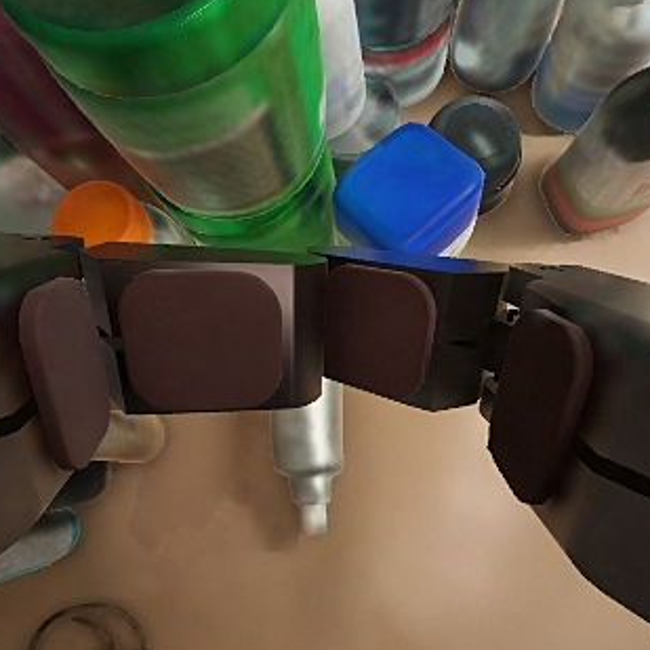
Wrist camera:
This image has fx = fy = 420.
what's the real distance the spot at <377, 289> to the container at <404, 72>
No need to be exact. Write numbers in words.
Answer: twenty-five centimetres
Is the container at <404, 72> located more distant from the camera compared to the spot at <43, 415>? (yes/no)
Answer: yes
Can you estimate how far the spot at <219, 184> is from the spot at <594, 478>? No need to be exact. Write numbers in words.
Answer: seventeen centimetres
Depth comparison between the spot at <70, 409> and the spot at <219, 184>: which is farther?
Answer: the spot at <219, 184>
The spot at <114, 186> and the spot at <594, 478>: which is further from the camera?
Answer: the spot at <114, 186>
Is it the spot at <354, 112> or the spot at <377, 289> that's closer to the camera?
Answer: the spot at <377, 289>
What distance is there between the spot at <354, 112> and the spot at <43, 415>? No need to be exact. Write numbers in words.
Answer: twenty-seven centimetres
how far is it the spot at <114, 186> to the spot at <70, 409>
No need to be exact. Write numbers in words.
Answer: seventeen centimetres
